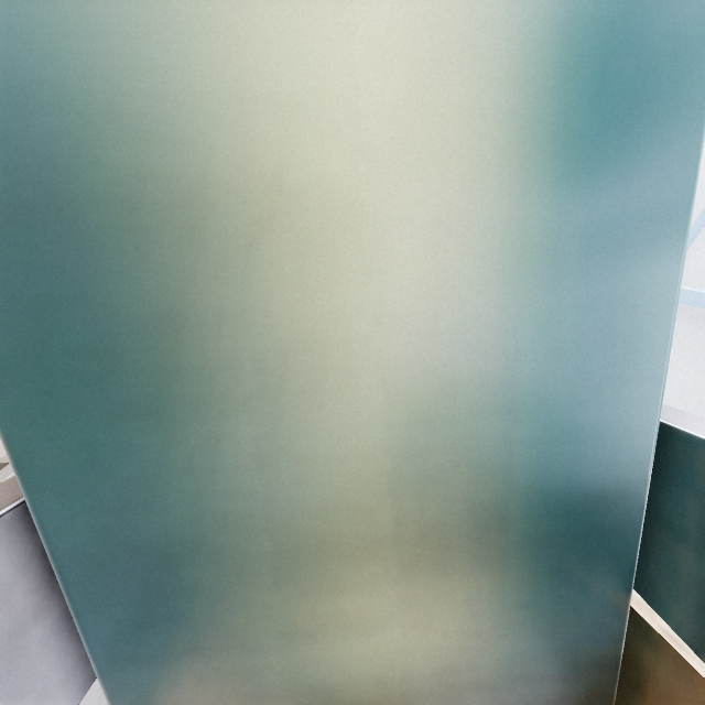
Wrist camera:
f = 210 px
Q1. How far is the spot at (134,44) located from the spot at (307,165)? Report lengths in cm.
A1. 1.4 centimetres

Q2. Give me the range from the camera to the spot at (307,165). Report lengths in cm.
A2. 1.7 centimetres

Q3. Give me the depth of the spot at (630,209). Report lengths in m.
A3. 0.019 metres

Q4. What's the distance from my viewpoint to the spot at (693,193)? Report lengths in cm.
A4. 1.9 centimetres

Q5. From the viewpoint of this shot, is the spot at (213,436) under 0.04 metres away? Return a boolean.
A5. True

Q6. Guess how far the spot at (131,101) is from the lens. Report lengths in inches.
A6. 0.6 inches

